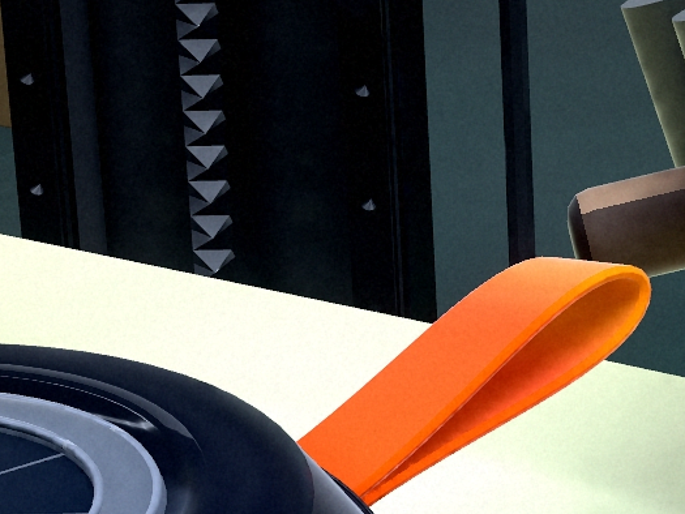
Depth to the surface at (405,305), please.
It's 114.1 centimeters away.
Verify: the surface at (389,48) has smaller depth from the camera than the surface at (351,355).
No.
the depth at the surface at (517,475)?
The surface at (517,475) sits about 56.6 centimeters away.
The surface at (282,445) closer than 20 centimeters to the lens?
No.
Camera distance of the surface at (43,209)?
I'd say 115.7 centimeters.
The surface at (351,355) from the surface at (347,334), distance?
Roughly 1.1 centimeters in a straight line.
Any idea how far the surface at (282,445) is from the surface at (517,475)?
It comes to 23.7 centimeters.
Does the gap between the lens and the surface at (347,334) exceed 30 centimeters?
Yes.
